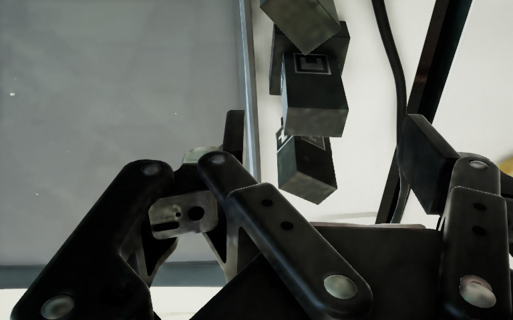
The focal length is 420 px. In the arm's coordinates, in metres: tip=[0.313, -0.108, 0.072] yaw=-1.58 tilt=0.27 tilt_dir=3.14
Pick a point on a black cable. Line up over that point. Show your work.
Black cable: pixel (395, 58)
Going straight down, the gripper lands at: (302, 12)
Error right in the picture ≈ 0.057 m
Error up in the picture ≈ -0.023 m
Picture right, in the arm's axes = (cos(yaw), sin(yaw)) = (cos(-1.58), sin(-1.58)) = (-0.009, -1.000)
Picture up, in the arm's axes = (-sin(yaw), cos(yaw)) = (1.000, -0.009)
Move = error right × picture right + error up × picture up = 0.057 × (-0.009, -1.000) + (-0.023) × (1.000, -0.009) = (-0.024, -0.057) m
New position = tip + move = (0.313, -0.108) + (-0.024, -0.057) = (0.289, -0.165) m
Length of the move = √((-0.024)² + (-0.057)²) = 0.062 m
Lined up to begin with (within 0.02 m)? 0.062 ≥ 0.02, so no
